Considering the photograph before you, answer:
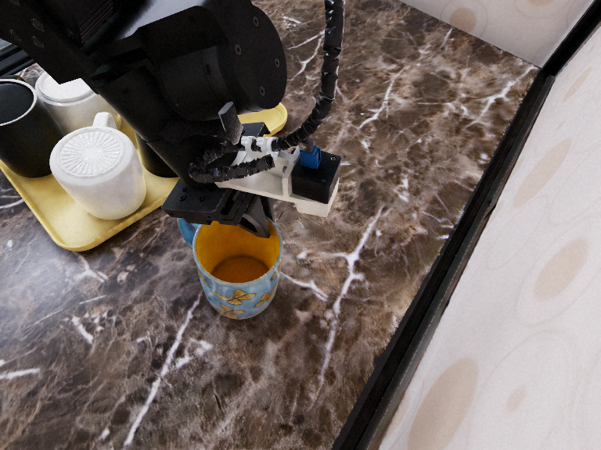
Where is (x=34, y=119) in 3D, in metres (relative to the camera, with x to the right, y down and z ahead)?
(-0.321, -0.128, 0.454)

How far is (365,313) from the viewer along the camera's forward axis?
0.470 m

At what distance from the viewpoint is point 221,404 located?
0.404 m

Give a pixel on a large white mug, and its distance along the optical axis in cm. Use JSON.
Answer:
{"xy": [89, 157], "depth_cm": 43.5}

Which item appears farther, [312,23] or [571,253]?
[312,23]

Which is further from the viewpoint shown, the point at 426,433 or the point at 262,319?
the point at 262,319

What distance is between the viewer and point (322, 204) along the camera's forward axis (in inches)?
11.27

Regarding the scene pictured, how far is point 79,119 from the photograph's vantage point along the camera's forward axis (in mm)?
503

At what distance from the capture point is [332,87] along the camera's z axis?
8.10 inches

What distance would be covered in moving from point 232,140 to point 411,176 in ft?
1.401

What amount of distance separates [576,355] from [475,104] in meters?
0.582

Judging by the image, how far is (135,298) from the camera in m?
0.450

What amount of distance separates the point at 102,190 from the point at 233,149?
23.1 cm

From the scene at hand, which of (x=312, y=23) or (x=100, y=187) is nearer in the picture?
(x=100, y=187)

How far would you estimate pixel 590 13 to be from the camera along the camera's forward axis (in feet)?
2.234

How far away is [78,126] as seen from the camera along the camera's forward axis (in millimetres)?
514

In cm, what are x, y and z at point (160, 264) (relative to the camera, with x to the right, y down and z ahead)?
(-17.6, 5.0, 47.4)

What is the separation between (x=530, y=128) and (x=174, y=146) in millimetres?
701
